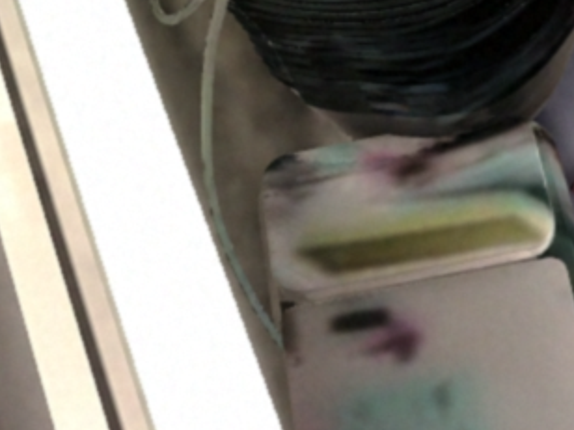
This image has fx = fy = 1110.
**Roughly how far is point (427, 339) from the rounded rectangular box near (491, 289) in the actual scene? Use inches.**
1.2in

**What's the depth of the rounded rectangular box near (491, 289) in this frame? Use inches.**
16.4in

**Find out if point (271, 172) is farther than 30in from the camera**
no

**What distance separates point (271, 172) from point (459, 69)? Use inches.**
3.5in

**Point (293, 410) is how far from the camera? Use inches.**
16.4in

